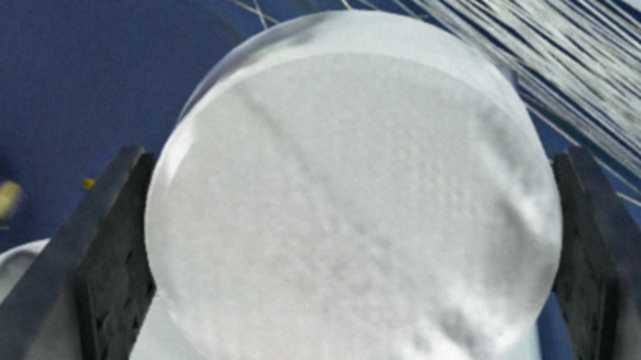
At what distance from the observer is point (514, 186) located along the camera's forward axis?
15.7 cm

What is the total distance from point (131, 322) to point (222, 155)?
3.1cm

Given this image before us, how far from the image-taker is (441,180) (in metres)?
0.157

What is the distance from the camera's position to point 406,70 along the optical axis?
150 mm

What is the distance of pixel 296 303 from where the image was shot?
0.169 m

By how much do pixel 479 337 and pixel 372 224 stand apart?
0.096 ft

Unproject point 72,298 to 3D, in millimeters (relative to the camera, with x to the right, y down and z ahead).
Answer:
(-34, 16, 139)

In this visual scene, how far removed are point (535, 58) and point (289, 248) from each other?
17.3 cm

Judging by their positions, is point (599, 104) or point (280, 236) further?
point (599, 104)

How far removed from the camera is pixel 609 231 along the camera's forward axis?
14.4 cm

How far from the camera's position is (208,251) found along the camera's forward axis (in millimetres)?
165

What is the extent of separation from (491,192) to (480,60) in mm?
24

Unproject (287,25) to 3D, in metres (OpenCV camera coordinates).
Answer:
(-0.006, -0.027, 0.168)

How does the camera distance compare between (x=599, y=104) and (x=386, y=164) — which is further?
(x=599, y=104)

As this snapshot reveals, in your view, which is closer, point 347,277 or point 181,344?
point 347,277

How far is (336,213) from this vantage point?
0.528 ft

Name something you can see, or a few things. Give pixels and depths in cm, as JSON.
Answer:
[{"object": "white round lid", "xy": [389, 274], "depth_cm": 16.5}]

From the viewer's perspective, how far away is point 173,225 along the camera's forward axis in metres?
0.163
